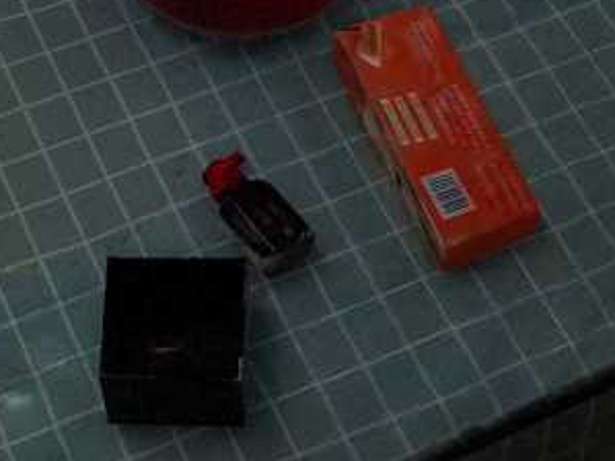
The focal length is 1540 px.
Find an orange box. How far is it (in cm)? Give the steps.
Location: (416, 126)
Endpoints: (383, 160), (484, 107)
Span in the image = sqrt((484 - 383)^2 + (160 - 107)^2) = 114 px
True span: about 9.5 cm
Depth = focal length * true span / span in the image = 1540 * 9.5 / 114 = 128.3 cm
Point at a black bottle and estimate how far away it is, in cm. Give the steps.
Location: (254, 229)
Endpoints: (240, 250), (290, 205)
Span in the image = sqrt((290 - 240)^2 + (250 - 205)^2) = 67 px
True span: about 5.3 cm
Depth = focal length * true span / span in the image = 1540 * 5.3 / 67 = 121.8 cm
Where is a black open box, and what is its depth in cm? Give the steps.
Location: (153, 340)
Endpoints: (172, 425), (176, 257)
Span in the image = sqrt((176 - 172)^2 + (425 - 257)^2) = 168 px
True span: about 12.6 cm
Depth = focal length * true span / span in the image = 1540 * 12.6 / 168 = 115.5 cm
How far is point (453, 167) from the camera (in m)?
1.242
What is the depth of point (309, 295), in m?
1.226
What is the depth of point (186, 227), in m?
1.258
